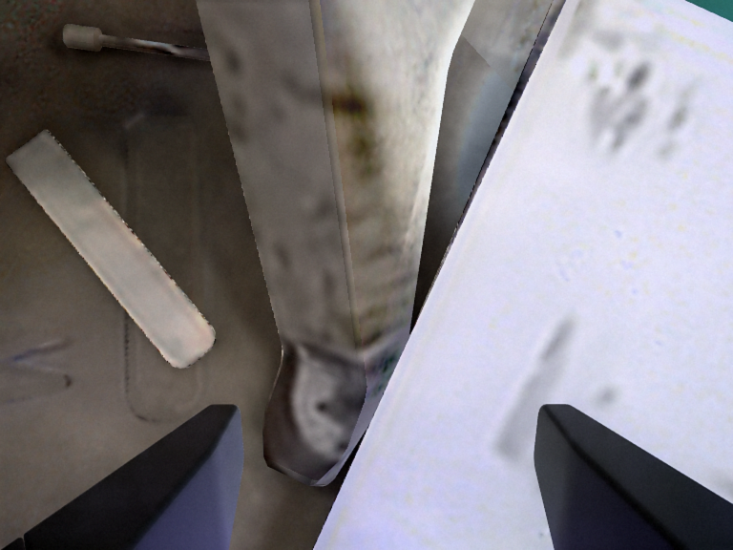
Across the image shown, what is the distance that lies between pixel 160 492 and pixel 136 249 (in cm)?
15.5

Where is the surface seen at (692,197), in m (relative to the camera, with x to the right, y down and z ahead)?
(0.085, -0.020, 0.161)

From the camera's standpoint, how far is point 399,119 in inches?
5.42

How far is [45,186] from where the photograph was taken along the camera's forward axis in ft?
0.683

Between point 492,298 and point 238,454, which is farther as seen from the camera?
point 492,298

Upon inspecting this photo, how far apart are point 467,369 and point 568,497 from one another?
0.076m

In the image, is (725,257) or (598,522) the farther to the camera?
(725,257)

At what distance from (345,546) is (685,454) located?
8.5 cm

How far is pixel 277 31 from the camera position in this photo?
110 mm

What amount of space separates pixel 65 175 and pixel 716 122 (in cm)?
20.0

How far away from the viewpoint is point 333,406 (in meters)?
0.171

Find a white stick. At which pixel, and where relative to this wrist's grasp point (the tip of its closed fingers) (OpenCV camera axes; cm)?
(181, 317), offset (-6.3, -1.0, 11.1)

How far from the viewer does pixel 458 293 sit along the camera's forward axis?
155 millimetres

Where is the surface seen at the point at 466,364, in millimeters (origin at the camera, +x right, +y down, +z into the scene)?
(25, 22, 152)

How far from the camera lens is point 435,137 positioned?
0.155 meters

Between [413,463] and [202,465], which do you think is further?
[413,463]

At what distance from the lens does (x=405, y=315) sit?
0.176 meters

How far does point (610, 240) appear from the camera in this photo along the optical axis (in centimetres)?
15.9

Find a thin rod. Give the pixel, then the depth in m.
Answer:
(69,37), 0.213 m
